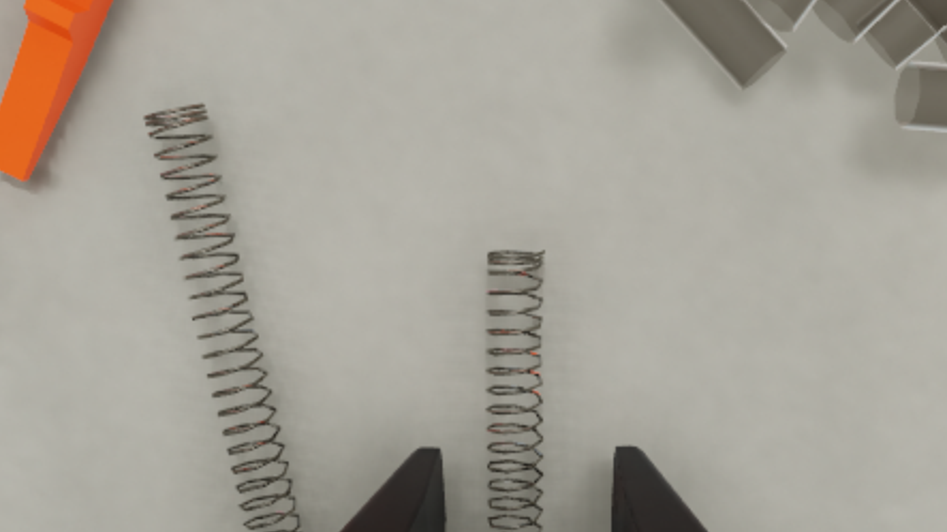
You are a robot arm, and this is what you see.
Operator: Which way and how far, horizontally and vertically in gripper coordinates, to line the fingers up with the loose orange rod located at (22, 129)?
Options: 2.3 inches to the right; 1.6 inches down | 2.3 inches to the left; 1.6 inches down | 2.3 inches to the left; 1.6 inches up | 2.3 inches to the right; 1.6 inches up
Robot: 2.3 inches to the left; 1.6 inches up
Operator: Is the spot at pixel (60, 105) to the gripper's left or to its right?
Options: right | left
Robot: left
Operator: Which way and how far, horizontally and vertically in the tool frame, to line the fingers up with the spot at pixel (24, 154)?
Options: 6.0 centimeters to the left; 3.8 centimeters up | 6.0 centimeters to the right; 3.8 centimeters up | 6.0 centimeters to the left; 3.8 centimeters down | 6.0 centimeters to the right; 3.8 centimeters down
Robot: 6.0 centimeters to the left; 3.8 centimeters up
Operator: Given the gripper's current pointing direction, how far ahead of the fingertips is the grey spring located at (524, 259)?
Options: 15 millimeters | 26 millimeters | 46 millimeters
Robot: 15 millimeters
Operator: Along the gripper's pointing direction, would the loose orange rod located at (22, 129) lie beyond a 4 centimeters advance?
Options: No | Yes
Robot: No
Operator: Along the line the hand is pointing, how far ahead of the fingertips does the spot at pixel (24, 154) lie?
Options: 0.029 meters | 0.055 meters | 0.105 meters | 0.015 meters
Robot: 0.015 meters
